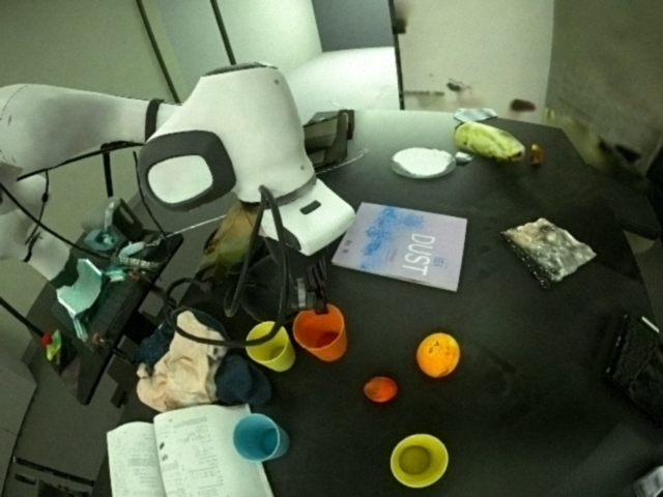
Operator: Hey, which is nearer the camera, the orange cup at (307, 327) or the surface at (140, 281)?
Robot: the orange cup at (307, 327)
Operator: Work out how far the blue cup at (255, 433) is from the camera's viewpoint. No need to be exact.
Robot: 16 inches
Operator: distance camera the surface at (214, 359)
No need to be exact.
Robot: 18 inches
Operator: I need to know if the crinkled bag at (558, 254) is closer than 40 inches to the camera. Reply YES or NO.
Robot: YES
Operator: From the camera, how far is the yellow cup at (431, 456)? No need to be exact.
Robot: 14 inches
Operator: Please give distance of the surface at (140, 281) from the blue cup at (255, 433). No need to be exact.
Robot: 22 inches
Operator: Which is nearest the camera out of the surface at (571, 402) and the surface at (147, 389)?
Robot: the surface at (571, 402)
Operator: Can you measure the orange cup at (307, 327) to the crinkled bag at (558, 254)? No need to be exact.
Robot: 23 inches
